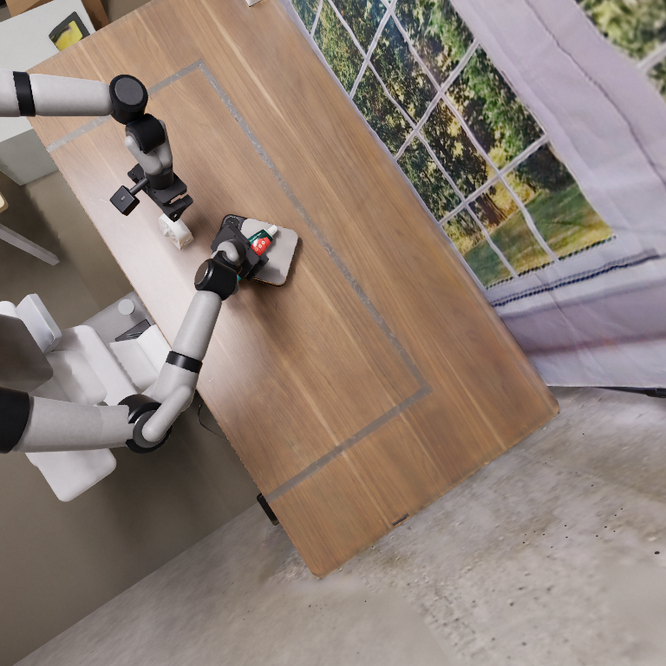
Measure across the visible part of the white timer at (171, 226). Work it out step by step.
Physical size ≈ 9.8 cm
Opposite edges: (162, 215), (187, 245)
Size in the image = √((187 − 162)² + (245 − 215)²) = 39 px
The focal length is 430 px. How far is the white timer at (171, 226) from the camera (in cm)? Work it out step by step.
Distance from the camera = focal length × physical size / size in the image = 430 × 9.8 / 39 = 108.1 cm
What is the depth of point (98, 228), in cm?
110.6
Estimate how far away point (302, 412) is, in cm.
107.5
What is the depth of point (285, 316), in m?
1.095
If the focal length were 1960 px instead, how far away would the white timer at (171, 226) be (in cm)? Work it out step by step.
Distance from the camera = focal length × physical size / size in the image = 1960 × 9.8 / 39 = 492.5 cm
